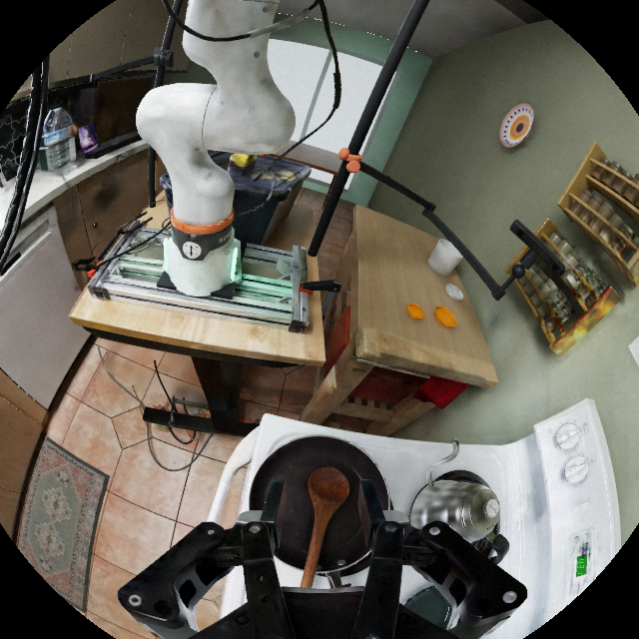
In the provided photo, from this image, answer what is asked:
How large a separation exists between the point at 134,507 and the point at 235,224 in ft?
4.098

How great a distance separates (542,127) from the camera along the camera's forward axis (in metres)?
0.558

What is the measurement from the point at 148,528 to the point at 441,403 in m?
1.323

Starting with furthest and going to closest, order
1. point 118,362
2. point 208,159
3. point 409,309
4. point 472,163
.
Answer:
point 118,362 > point 472,163 > point 409,309 > point 208,159

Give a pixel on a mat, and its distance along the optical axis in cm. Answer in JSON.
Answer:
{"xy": [83, 483], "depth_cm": 68.3}

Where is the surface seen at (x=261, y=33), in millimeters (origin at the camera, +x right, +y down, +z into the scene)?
(-55, -269, 134)

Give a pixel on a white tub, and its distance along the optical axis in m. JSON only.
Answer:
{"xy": [441, 255], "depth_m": 0.954}

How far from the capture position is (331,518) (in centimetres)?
29.9

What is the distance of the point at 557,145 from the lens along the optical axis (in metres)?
0.503

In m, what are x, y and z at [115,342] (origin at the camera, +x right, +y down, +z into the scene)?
(-1.208, 0.139, 1.212)

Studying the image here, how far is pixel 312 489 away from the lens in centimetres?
30.7

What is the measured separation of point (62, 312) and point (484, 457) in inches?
66.15

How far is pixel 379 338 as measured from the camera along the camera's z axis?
648 mm

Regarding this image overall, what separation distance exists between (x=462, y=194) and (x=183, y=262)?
1.379 meters

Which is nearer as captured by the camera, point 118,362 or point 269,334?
point 269,334

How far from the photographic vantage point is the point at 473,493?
10.85 inches

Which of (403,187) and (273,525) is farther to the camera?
(403,187)

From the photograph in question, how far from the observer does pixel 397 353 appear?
633 millimetres

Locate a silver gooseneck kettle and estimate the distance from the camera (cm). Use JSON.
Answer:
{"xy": [426, 501], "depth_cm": 32.3}

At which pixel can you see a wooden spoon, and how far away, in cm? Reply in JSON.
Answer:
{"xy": [329, 498], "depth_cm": 30.8}

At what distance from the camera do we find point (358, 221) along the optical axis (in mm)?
1084
